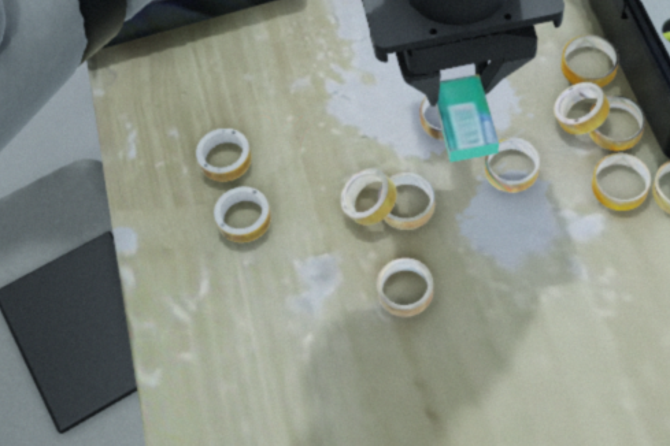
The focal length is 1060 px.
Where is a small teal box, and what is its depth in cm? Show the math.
Pixel: (474, 137)
Endpoints: (439, 124), (490, 111)
Size in the image = √((490 - 439)² + (124 - 111)²) = 53 px
Actual size ≈ 3.1 cm
Distance = focal length · actual size / size in the image = 1060 · 3.1 / 53 = 62.0 cm
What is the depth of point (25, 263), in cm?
125.8
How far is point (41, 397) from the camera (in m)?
1.169
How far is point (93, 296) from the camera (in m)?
1.227
